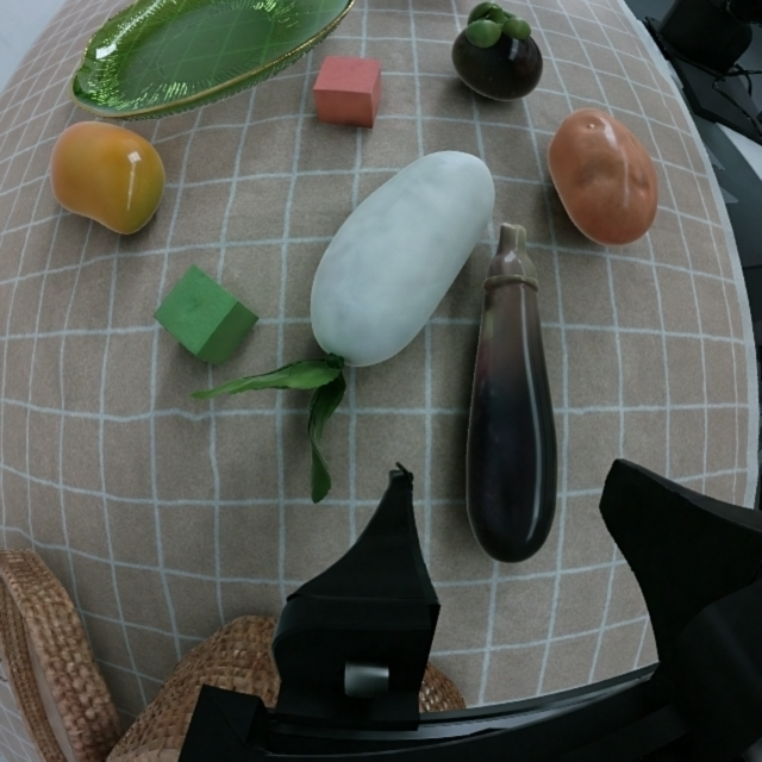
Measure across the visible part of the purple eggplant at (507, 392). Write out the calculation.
Physical size ≈ 3.7 cm
Endpoints: (472, 392), (551, 392)
Size in pixels = 551 − 472 = 79 px
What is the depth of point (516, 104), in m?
0.22
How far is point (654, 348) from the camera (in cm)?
20.6
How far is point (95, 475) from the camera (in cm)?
19.6
